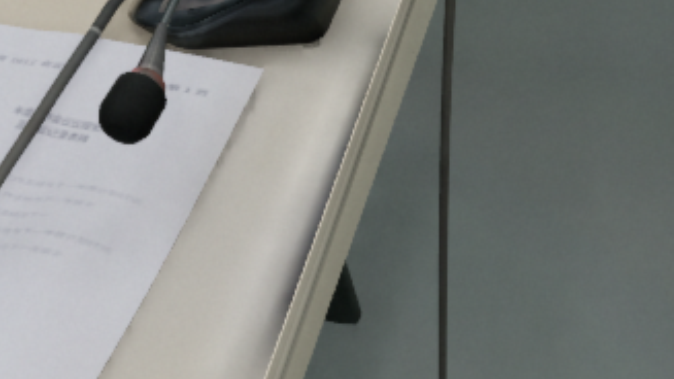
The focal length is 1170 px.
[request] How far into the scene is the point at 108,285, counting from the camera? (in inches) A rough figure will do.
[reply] 23 inches.
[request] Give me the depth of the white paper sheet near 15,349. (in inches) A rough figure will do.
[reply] 22 inches.
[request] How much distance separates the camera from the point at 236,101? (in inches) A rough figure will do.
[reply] 27 inches.
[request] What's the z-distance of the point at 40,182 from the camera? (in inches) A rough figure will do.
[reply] 25 inches.
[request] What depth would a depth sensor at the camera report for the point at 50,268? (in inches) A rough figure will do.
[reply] 23 inches.
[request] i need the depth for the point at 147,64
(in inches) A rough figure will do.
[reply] 23 inches.
